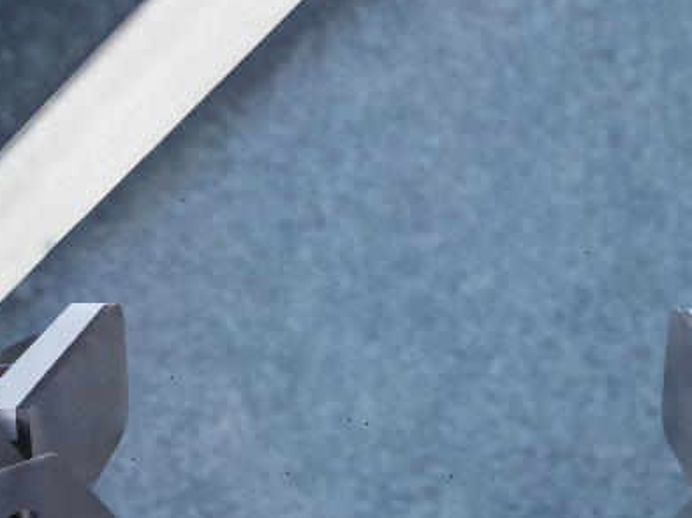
Would moving the gripper 30 centimetres in its pointing direction leave it still before the spot at pixel (435, 2)? No
To line the tool tip up with the spot at pixel (435, 2), do you move up or down in the image? Up
